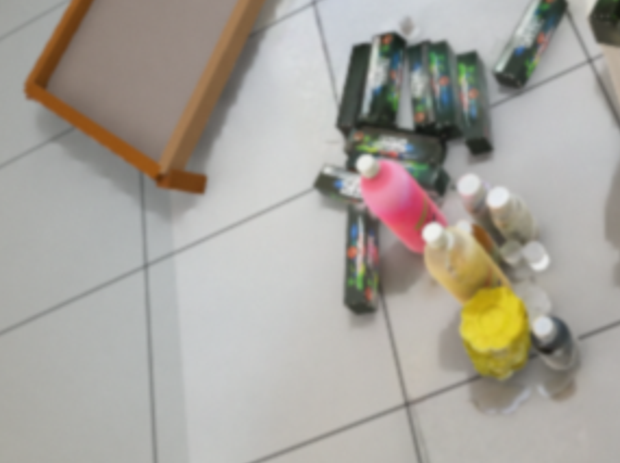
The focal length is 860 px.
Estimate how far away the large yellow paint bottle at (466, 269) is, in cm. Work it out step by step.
Real size ≈ 6.6 cm
Opposite edges: (446, 288), (486, 252)
Apparent size = √((486 − 446)² + (288 − 252)²) = 54 px
Distance = focal length × real size ÷ apparent size = 860 × 6.6 ÷ 54 = 105.1 cm
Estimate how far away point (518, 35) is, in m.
1.295
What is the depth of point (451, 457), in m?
1.073
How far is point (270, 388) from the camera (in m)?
1.235
